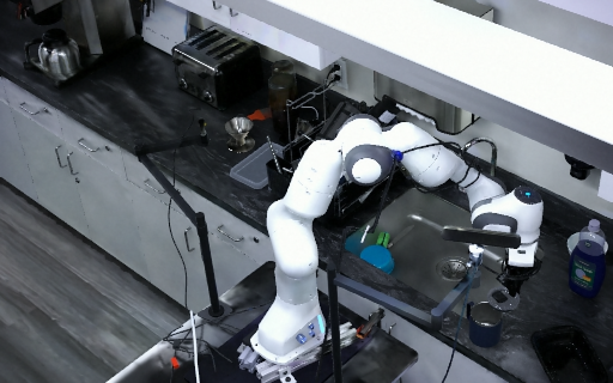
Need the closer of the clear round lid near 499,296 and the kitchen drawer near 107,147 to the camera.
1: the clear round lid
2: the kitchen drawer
1

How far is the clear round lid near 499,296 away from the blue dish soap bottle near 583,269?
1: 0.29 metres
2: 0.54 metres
1

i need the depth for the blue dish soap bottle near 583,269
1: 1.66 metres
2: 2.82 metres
2

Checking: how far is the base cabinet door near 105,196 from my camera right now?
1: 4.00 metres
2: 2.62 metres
1

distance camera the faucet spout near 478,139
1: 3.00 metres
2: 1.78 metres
1

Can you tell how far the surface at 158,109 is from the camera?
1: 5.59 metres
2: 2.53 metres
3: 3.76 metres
3

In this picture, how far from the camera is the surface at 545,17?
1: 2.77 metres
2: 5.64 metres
1

